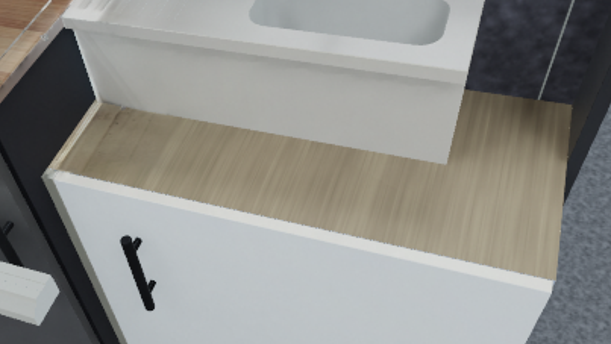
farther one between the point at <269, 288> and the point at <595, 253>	The point at <595, 253>
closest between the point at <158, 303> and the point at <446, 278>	The point at <446, 278>
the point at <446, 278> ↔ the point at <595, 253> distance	69 cm
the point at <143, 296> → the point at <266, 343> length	15 cm
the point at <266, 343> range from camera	75 cm
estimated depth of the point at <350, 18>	65 cm
